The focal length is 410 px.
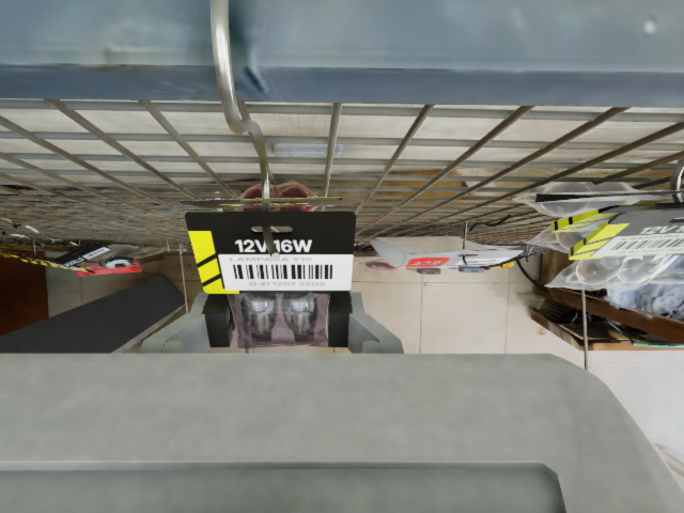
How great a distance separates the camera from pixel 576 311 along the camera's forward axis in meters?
1.405

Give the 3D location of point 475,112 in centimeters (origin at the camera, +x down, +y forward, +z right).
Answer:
(-3.9, 11.4, 3.6)

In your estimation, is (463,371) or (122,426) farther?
(463,371)

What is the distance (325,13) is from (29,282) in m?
1.744

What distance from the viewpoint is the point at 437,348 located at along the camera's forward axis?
163.4cm

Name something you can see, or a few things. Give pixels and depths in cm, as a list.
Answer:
- card (386, 250): 55.2 cm
- bulb packet (586, 196): 15.4 cm

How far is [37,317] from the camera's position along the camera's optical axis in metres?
1.456

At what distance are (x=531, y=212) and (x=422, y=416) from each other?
0.229 meters

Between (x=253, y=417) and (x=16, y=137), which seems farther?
(x=16, y=137)

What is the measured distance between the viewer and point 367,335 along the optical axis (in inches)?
6.05

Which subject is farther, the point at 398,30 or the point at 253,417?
the point at 253,417

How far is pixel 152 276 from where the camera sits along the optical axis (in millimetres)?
1532

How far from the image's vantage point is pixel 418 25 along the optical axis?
78 mm

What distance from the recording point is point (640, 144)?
0.135 metres

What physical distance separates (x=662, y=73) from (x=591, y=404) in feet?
0.266

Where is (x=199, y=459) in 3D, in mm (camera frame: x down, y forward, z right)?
(49, 97, -34)

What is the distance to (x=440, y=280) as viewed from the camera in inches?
63.25
